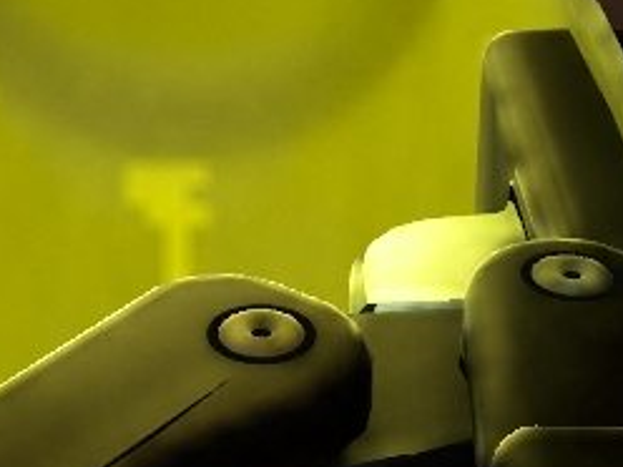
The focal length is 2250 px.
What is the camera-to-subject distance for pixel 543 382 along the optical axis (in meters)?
0.12

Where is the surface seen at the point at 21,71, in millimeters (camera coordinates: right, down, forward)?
(-30, -17, 233)

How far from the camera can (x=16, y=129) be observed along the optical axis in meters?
0.23

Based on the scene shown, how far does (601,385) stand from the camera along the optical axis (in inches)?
4.58

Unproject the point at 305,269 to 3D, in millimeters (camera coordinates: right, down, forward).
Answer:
(-1, 3, 213)

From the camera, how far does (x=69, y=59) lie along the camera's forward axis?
0.23 metres

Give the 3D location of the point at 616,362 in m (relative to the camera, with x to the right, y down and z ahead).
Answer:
(0.016, 0.007, 0.119)

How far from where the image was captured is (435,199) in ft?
0.67

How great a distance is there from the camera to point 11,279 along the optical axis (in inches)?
8.29

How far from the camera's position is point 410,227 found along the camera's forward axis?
0.471 ft

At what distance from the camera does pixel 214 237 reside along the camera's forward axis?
222 millimetres

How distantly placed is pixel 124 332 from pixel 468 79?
9.4 cm

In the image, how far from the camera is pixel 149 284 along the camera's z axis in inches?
8.50
